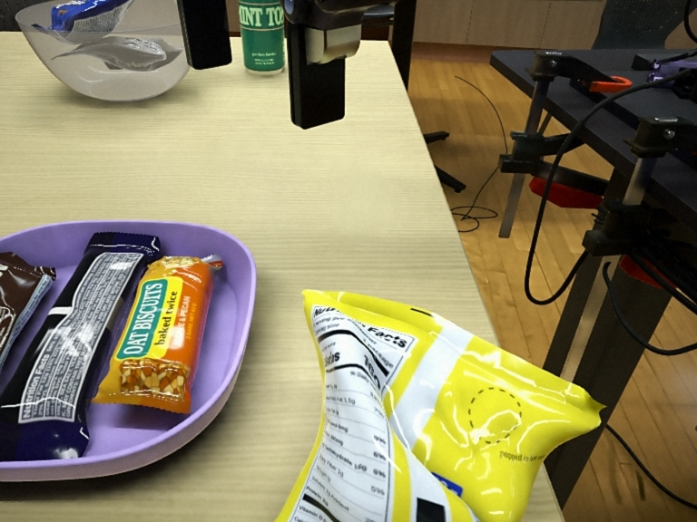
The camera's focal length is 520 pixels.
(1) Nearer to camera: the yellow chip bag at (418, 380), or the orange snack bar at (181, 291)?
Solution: yellow chip bag
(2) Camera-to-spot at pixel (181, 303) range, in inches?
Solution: 11.4
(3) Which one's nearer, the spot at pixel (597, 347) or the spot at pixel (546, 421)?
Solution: spot at pixel (546, 421)
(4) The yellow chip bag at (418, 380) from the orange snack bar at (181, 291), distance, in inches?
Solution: 6.3
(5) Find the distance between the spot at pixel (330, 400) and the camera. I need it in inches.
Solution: 7.7
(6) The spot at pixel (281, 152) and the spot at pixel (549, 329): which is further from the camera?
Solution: spot at pixel (549, 329)
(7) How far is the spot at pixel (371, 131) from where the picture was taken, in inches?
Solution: 22.3
